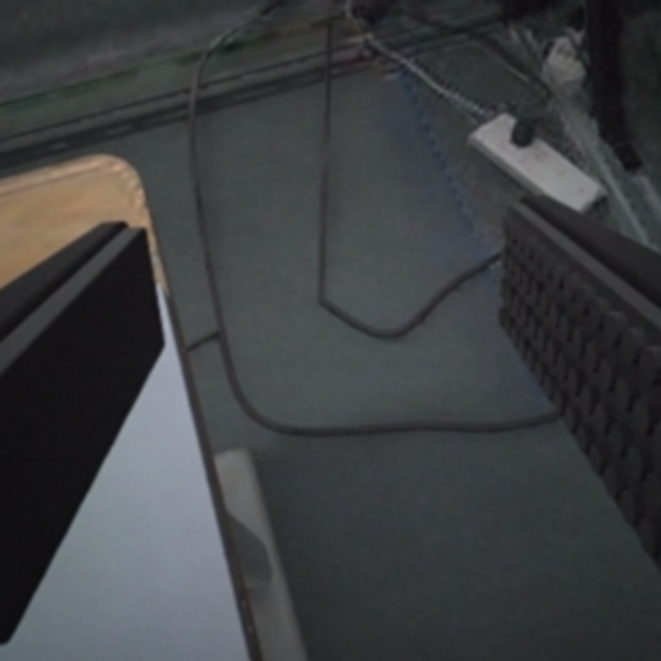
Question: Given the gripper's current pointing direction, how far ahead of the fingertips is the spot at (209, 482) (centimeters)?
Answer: 14.5 centimeters

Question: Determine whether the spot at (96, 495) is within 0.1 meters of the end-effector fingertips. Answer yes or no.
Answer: no

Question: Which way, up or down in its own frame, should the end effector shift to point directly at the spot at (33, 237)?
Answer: down

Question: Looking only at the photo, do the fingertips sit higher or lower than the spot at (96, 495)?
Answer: higher

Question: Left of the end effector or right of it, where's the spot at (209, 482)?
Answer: left

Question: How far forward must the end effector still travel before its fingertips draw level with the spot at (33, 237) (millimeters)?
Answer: 257 millimeters

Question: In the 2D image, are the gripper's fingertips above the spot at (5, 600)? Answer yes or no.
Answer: yes

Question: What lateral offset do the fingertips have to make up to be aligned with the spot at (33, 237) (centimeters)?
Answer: left 15.8 centimeters

